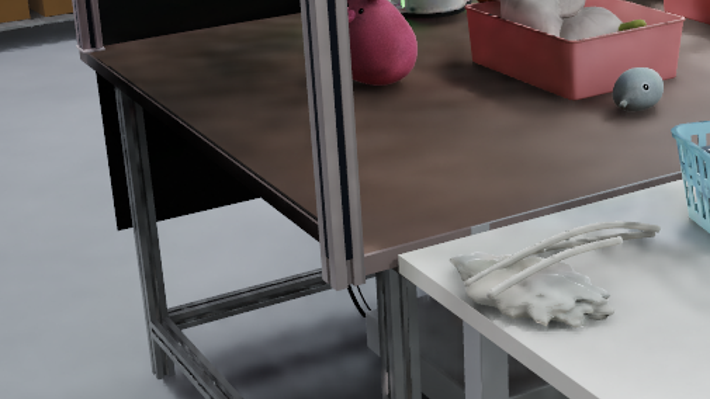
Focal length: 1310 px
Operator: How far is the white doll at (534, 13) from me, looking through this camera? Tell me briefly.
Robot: 218 cm, roughly.
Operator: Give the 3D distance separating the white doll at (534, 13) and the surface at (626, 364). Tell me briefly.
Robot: They're about 99 cm apart.
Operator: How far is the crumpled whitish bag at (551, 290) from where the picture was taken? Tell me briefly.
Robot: Roughly 142 cm.
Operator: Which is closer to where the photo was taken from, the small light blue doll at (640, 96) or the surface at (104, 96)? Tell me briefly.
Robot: The small light blue doll at (640, 96) is the nearer one.
